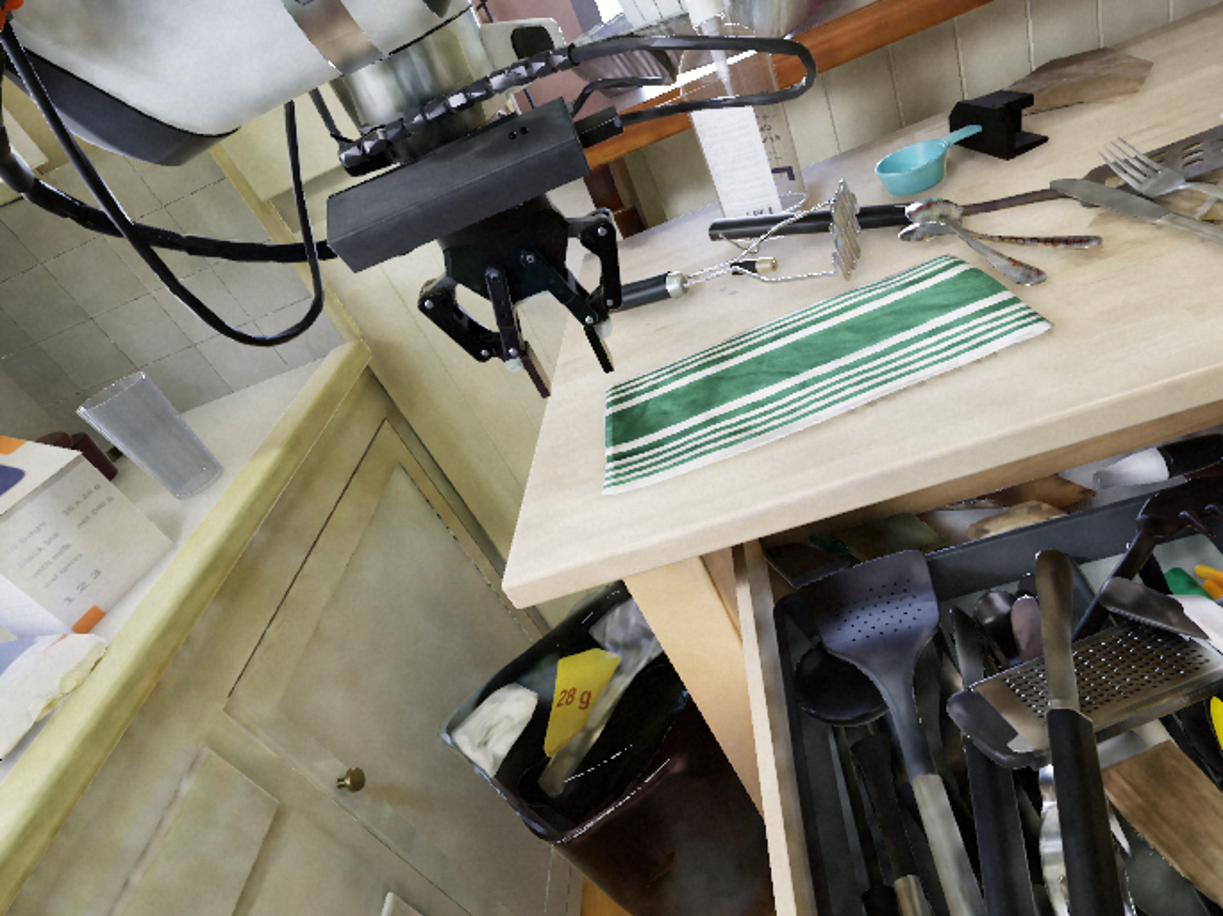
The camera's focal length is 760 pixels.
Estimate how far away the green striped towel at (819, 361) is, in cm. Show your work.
True size ≈ 32.2 cm
Edge pixels: (605, 446), (1006, 287)
Size in the image = √((1006 - 605)² + (446 - 287)²) = 431 px
Distance from the camera = focal length · true size / size in the image = 760 · 32.2 / 431 = 56.8 cm
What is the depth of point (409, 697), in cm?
103.8
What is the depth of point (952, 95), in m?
0.97
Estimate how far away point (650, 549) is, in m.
0.50
